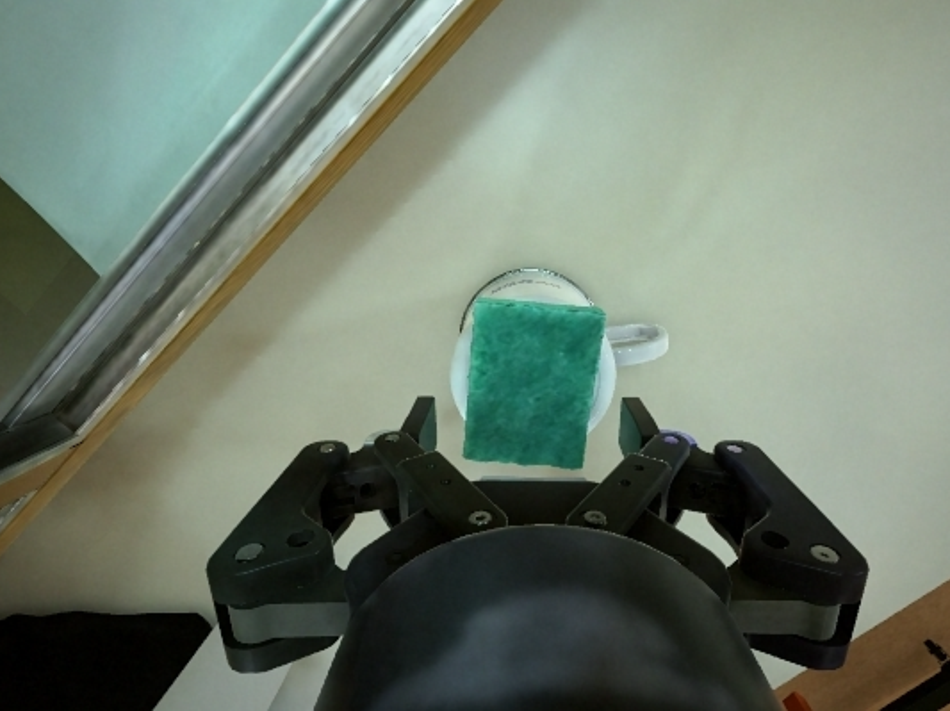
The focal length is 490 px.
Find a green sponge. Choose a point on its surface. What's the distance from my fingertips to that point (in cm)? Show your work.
Where the fingertips would meet: at (528, 412), depth ~ 21.3 cm
Green sponge: at (514, 359), depth ~ 22.8 cm
Ahead = object depth - fingertip depth = 22.8 - 21.3 = 1.5 cm
Right of the fingertips ~ -0.6 cm
Down from the fingertips ~ -2.3 cm
Distance = sqrt(ahead**2 + right**2 + down**2) = sqrt(1.5**2 + (-0.6)**2 + (-2.3)**2) = 2.8 cm
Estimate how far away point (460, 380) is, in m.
0.251
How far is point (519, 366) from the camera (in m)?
0.228
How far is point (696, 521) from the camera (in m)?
0.375
